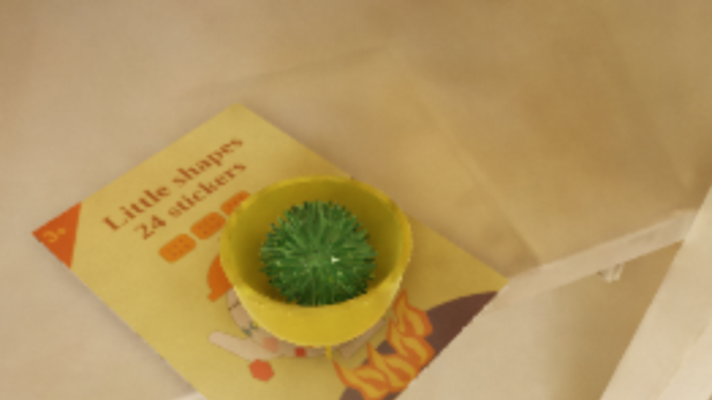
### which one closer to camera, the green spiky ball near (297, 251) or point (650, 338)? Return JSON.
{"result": "green spiky ball near (297, 251)"}

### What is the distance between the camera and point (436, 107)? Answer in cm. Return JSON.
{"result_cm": 33.5}

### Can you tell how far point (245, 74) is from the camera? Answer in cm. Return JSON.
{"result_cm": 35.1}

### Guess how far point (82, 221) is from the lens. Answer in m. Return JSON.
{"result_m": 0.283}

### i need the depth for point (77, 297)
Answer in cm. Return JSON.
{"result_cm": 26.2}

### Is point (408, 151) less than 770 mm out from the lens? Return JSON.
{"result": true}

